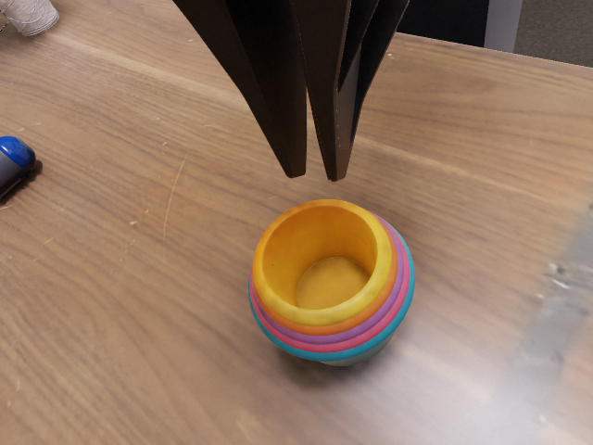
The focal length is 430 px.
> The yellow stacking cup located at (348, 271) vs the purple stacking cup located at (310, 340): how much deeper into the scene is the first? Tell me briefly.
Looks like 0.043m.
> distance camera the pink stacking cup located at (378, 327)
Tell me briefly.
0.165m or so.
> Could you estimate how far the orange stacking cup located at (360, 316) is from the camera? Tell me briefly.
About 0.160m from the camera.
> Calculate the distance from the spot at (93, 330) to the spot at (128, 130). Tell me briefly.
About 0.175m, straight-line.
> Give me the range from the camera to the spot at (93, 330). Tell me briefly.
Somewhere near 0.256m.
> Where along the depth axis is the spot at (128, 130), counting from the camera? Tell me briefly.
I'd estimate 0.358m.
